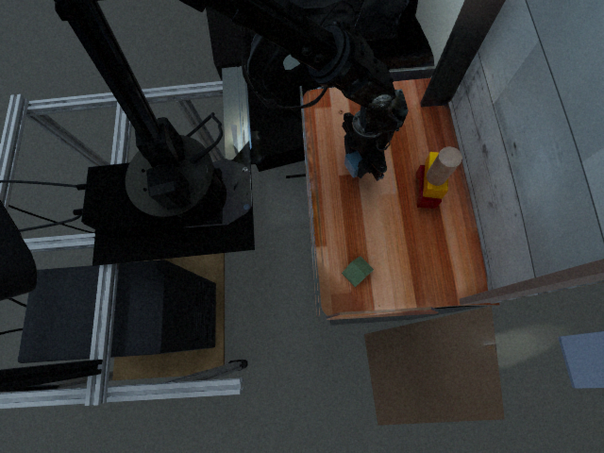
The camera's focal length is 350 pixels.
Query: Looking at this photo, what's the depth of the red arch block at 434,205? Answer in cm. Round it. Use a full sentence.
Result: The red arch block at 434,205 has a depth from the camera of 54 centimetres.
Query: Pick the farther one: point 24,244 or the beige cylinder at 442,166. Use a full sentence.
Result: Of point 24,244 and the beige cylinder at 442,166, the camera is farther from the beige cylinder at 442,166.
Query: How far is point 130,119 from where the picture was taken? Answer in cm. Round it. Use a full sentence.
Result: From the viewpoint of this photo, point 130,119 is 34 centimetres away.
Query: quick check: the green wedge block at 352,270 or point 131,119 closer to cam? Use a full sentence.
Result: For the green wedge block at 352,270 versus point 131,119, closer to the camera is point 131,119.
Query: i need the depth for point 313,6
Answer in cm. Round it. Tell me briefly.
Result: The range from the camera to point 313,6 is 66 centimetres.
